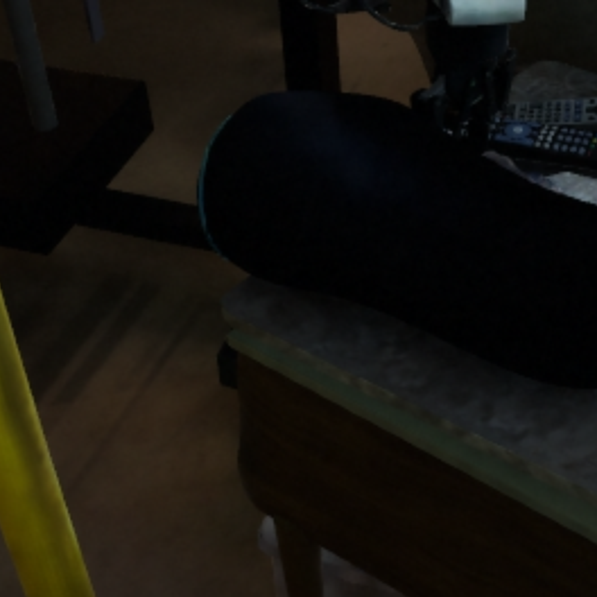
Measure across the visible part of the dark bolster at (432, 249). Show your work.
Real span ≈ 15.2 cm
Opposite edges: (405, 323), (471, 147)
Span in pixels = √((471 − 405)² + (323 − 147)²) = 188 px
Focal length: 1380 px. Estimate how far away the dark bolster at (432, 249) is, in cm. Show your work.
Depth = focal length × real span / span in pixels = 1380 × 15.2 / 188 = 111.6 cm
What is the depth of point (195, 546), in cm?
177.8
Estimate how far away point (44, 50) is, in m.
2.779
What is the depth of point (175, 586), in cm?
173.0
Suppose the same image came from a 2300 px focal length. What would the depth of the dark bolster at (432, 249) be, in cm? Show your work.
Depth = focal length × real span / span in pixels = 2300 × 15.2 / 188 = 186.0 cm
